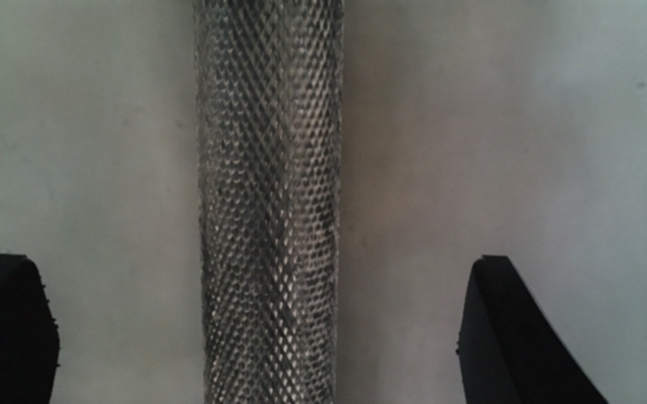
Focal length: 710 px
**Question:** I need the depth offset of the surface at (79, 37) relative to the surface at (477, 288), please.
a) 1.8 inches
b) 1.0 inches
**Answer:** a

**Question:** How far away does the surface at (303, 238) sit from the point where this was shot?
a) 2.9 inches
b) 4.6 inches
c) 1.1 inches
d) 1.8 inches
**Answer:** b

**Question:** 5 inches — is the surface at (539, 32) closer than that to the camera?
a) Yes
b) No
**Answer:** b

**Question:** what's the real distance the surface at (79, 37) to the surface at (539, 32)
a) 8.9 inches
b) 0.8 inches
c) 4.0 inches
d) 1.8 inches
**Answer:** c

